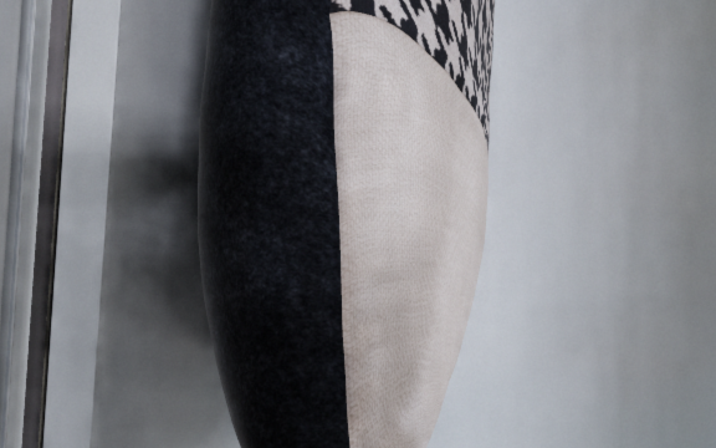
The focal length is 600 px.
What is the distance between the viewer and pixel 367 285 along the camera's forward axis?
0.171 meters

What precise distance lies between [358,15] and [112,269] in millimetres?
119

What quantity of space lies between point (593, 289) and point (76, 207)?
0.548 metres

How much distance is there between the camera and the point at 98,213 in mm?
203

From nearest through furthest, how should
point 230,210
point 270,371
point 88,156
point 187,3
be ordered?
1. point 270,371
2. point 230,210
3. point 88,156
4. point 187,3

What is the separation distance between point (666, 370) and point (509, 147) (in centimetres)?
28.1

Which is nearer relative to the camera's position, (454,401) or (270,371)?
(270,371)

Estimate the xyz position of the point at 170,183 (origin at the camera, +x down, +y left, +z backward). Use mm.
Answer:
(-16, 76, -246)

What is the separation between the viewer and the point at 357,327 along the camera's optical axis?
16.5 cm

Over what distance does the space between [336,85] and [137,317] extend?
0.117m

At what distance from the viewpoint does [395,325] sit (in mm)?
178

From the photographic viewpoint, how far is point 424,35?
0.694 feet

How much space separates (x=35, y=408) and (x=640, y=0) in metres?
0.648

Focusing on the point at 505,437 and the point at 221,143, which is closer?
the point at 221,143

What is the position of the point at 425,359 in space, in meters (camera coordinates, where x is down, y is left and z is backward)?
(0.043, -0.022, -0.194)

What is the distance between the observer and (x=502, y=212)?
642 millimetres

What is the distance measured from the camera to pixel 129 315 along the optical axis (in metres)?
0.223

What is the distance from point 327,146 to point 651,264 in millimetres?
540

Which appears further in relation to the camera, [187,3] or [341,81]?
[187,3]

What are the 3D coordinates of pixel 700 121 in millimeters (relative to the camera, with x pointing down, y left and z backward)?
(-105, -351, -608)

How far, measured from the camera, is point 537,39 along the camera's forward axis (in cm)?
63.5

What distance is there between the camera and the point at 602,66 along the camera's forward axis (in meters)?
0.624

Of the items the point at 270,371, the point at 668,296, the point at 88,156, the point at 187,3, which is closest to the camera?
the point at 270,371
